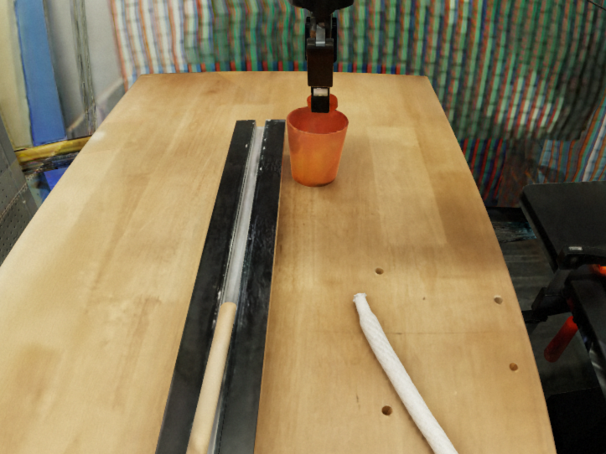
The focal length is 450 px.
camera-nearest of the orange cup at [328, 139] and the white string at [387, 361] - the white string
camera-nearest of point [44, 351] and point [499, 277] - point [44, 351]
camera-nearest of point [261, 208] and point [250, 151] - point [261, 208]
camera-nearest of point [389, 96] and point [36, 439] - point [36, 439]
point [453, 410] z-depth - 35 cm
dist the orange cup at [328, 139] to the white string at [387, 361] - 27 cm
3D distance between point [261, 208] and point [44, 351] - 27 cm
